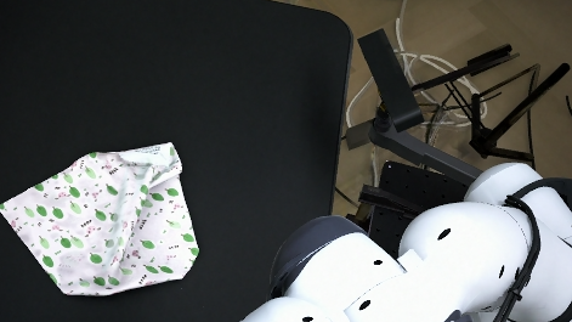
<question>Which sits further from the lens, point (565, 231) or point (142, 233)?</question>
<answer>point (142, 233)</answer>
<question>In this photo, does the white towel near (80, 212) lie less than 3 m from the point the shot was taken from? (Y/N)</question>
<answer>Y</answer>
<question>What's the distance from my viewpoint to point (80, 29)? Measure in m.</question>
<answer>approx. 1.93 m</answer>
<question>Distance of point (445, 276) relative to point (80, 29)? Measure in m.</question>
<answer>approx. 1.01 m</answer>
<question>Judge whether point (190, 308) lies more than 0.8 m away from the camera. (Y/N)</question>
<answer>Y</answer>
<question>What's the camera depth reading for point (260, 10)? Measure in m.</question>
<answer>approx. 2.01 m</answer>
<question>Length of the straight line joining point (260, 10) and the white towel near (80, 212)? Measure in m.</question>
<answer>approx. 0.50 m</answer>
